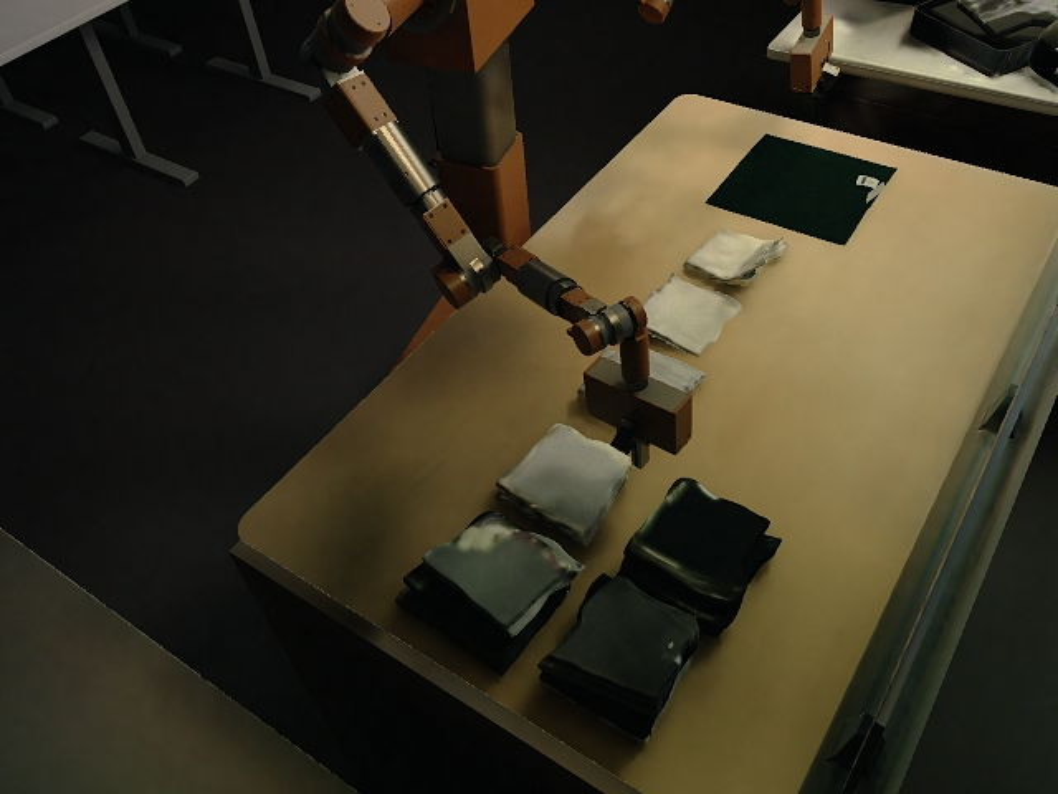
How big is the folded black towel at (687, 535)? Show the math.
Physical span ≈ 14.9 cm
Endpoints: (649, 514), (741, 564)
Apparent span = √((741 − 649)² + (564 − 514)²) = 105 px
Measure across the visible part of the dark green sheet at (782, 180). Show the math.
Physical span ≈ 30.0 cm
Endpoints: (735, 166), (869, 206)
Apparent span = √((869 − 735)² + (206 − 166)²) = 140 px
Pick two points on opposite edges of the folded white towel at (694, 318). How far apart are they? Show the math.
Physical span ≈ 14.6 cm
Endpoints: (649, 296), (720, 331)
Apparent span = √((720 − 649)² + (331 − 296)²) = 79 px
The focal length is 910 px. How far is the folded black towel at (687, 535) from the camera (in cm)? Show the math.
Depth = focal length × physical span / apparent span = 910 × 14.9 / 105 = 129.1 cm
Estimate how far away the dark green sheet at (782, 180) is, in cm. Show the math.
Depth = focal length × physical span / apparent span = 910 × 30.0 / 140 = 195.0 cm
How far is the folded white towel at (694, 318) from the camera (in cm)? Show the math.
Depth = focal length × physical span / apparent span = 910 × 14.6 / 79 = 168.2 cm
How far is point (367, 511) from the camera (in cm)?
144.1
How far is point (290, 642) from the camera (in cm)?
144.3
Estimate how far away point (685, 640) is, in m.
1.134
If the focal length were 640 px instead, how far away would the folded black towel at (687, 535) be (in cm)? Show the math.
Depth = focal length × physical span / apparent span = 640 × 14.9 / 105 = 90.8 cm
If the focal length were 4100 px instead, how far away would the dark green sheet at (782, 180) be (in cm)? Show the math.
Depth = focal length × physical span / apparent span = 4100 × 30.0 / 140 = 878.6 cm
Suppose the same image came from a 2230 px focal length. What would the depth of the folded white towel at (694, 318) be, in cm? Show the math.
Depth = focal length × physical span / apparent span = 2230 × 14.6 / 79 = 412.1 cm
